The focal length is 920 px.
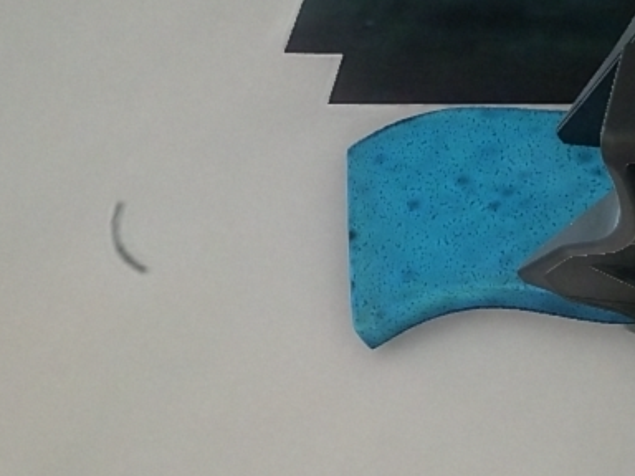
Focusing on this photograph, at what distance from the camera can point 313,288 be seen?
293mm

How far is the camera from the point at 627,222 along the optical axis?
0.506ft

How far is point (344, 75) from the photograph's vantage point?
0.332 meters

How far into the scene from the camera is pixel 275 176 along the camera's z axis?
12.71 inches

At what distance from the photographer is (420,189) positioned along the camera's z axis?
27.6 centimetres

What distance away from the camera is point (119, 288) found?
1.076ft

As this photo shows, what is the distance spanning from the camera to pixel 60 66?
0.405 m

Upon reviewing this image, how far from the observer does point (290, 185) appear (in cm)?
31.8

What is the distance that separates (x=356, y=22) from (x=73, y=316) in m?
0.147

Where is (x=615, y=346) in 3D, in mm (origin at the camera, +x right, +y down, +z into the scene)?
(80, 29, 241)

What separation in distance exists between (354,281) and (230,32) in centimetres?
14.5

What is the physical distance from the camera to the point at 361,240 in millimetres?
277

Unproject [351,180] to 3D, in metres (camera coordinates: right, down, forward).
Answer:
(0.011, -0.018, 0.289)

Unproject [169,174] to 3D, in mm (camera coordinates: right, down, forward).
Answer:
(-54, -24, 345)

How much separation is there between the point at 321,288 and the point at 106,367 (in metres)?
0.078
